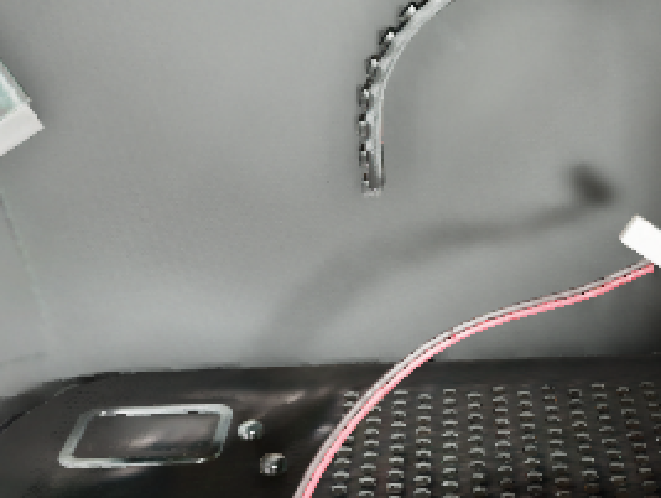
**Question:** Point (300, 325) is how far from the camera?
**Answer:** 28.5 centimeters

**Question:** How far into the scene is point (221, 149), counting from the camera?
**Answer:** 27.5 centimeters

**Question:** Give me the range from the camera to point (162, 179).
**Answer:** 27.8 centimeters

**Question:** Depth reading at point (219, 95)?
**Answer:** 27.2 centimeters

**Question:** distance camera point (412, 273)
**Answer:** 28.0 centimeters

